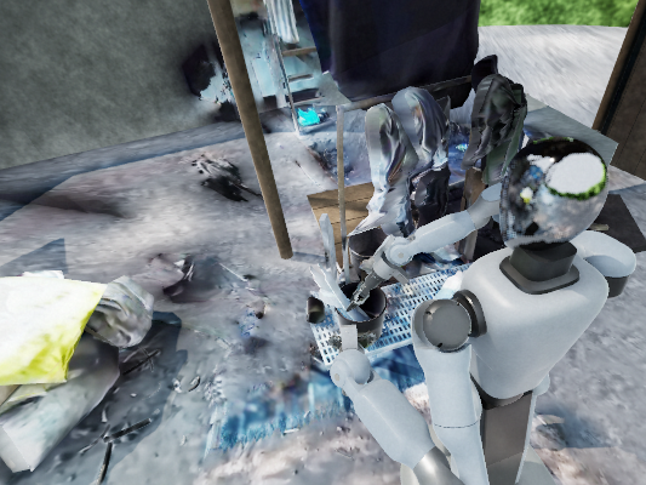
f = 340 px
Taking depth into account, the blue metal grate at 390,290 and the spot at 86,406 are 1530 mm apart.
The picture puts the blue metal grate at 390,290 at a depth of 1541 mm.
The depth of the spot at 459,250 exceeds that of the spot at 456,100 by 436 mm.
Of the spot at 86,406 and the spot at 464,76, the one with the larger depth is the spot at 86,406.
The depth of the spot at 499,115 is 1023 mm.
